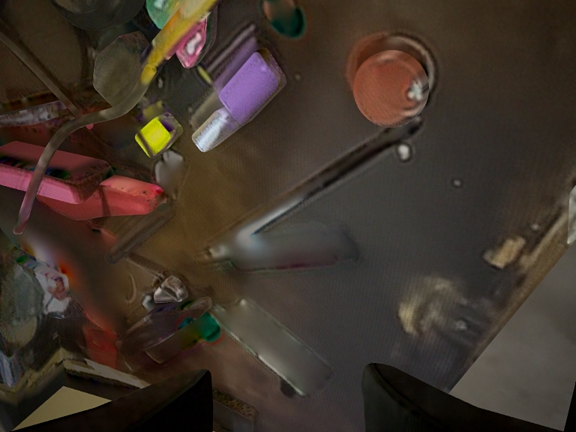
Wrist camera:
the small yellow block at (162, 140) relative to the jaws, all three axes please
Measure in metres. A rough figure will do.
left 0.07, up 0.02 and forward 0.22

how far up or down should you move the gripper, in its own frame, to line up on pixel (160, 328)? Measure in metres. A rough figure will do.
down 0.12

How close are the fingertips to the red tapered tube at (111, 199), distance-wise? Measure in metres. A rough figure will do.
0.28

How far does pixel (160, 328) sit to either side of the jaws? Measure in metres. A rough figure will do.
left 0.09

